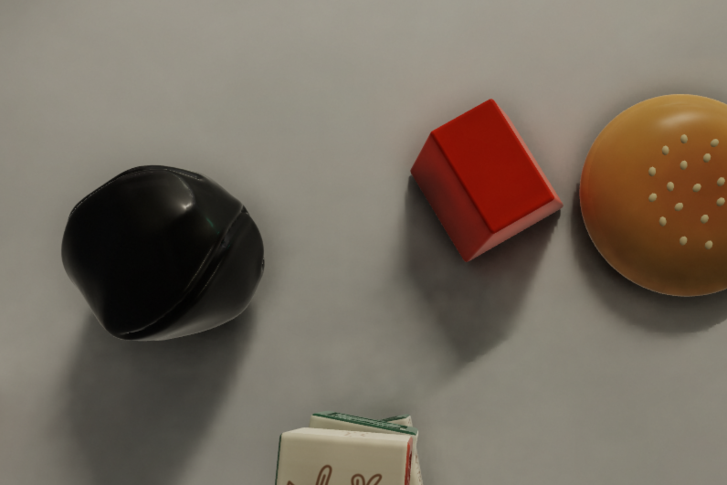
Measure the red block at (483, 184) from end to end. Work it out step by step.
Physical size ≈ 4.5 cm
Edge pixels: (446, 122), (514, 234)
Size in the image = sqrt((514 - 446)^2 + (234 - 122)^2) = 131 px
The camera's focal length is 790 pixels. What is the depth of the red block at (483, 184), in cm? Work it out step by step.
Distance from the camera = focal length * physical size / size in the image = 790 * 4.5 / 131 = 27.1 cm
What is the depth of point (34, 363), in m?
0.281
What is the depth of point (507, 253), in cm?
28.5
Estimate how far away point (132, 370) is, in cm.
28.0
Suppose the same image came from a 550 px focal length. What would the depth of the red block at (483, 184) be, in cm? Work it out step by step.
Distance from the camera = focal length * physical size / size in the image = 550 * 4.5 / 131 = 18.9 cm
